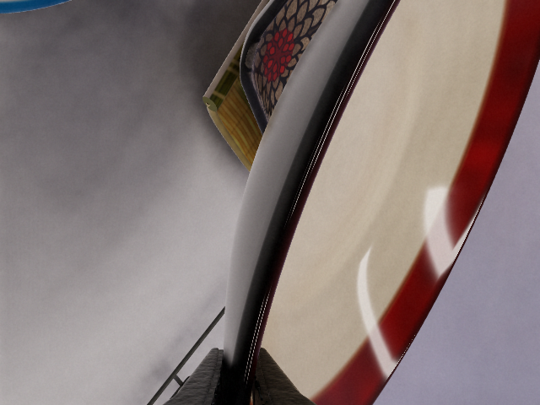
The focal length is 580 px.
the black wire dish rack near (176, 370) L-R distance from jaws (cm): left: 5.2
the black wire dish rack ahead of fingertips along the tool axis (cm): 16.0
